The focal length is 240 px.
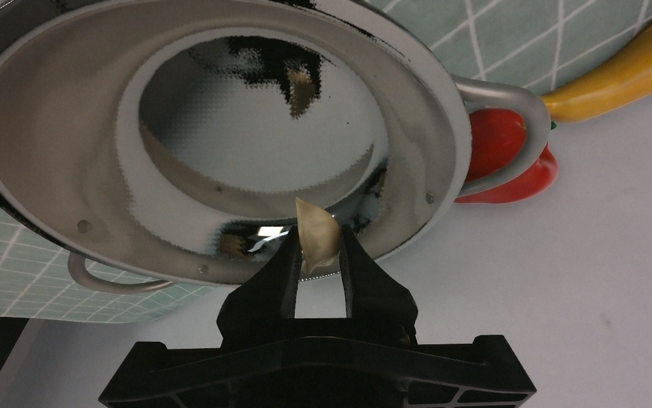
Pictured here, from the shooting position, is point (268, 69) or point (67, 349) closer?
point (268, 69)

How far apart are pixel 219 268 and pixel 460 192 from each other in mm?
247

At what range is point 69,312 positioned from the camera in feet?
1.56

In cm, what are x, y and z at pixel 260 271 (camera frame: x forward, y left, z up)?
(10.8, 3.0, -3.1)

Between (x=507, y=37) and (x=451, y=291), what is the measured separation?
19.9 centimetres

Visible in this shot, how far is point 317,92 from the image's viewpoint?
168 millimetres

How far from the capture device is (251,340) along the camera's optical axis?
3.12 inches

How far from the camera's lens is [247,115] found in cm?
17.6

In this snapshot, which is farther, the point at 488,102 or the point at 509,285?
the point at 509,285

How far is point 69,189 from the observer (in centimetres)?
15.4

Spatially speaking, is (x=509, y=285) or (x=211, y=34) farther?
(x=509, y=285)

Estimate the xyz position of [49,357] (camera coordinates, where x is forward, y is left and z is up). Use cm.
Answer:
(125.8, 147.2, -81.5)

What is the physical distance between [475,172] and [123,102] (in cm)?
25.1

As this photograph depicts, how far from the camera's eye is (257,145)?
0.20 m

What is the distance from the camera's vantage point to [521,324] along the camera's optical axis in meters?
0.18

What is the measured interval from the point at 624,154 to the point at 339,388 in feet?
0.88

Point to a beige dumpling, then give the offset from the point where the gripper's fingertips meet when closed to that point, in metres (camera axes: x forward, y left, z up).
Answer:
(314,247), offset (-0.020, 0.004, -0.003)

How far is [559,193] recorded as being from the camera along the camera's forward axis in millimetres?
197
